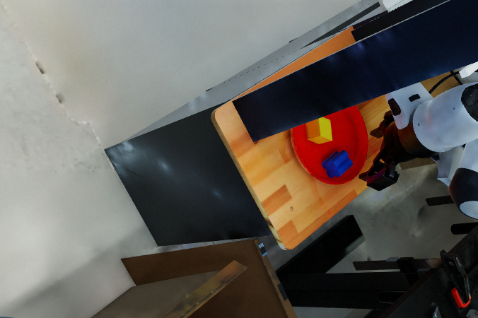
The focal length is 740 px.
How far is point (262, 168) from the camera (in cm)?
131.3
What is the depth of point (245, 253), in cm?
149.8
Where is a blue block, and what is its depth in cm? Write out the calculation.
Position in the image: (339, 165)
Edge pixels: (326, 172), (348, 154)
Size in the image = sqrt((348 - 326)^2 + (172 - 154)^2) = 28 px
Actual size: about 5.2 cm
Depth = focal length * actual size / size in the image = 740 * 5.2 / 28 = 137.4 cm
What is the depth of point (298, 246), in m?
2.044
